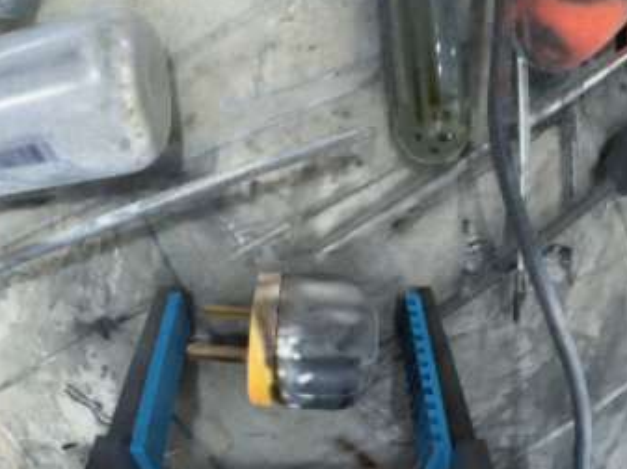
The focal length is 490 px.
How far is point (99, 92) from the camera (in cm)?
9.4
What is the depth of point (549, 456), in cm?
15.4
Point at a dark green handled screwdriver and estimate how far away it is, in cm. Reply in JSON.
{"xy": [415, 30], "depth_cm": 11.4}
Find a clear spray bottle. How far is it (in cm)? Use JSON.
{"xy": [120, 107], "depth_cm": 9.7}
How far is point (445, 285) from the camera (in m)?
0.144
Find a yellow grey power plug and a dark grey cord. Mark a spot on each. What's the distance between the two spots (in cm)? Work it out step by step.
Yellow grey power plug: at (317, 367), depth ≈ 11.1 cm
Dark grey cord: at (559, 321), depth ≈ 11.1 cm
Gap in the image plane ≈ 6.2 cm
Depth gap = 11.1 - 11.1 = 0.0 cm
Straight-line distance = √(gap in the image plane² + depth gap²) = √(6.2² + 0.0²) = 6.2 cm
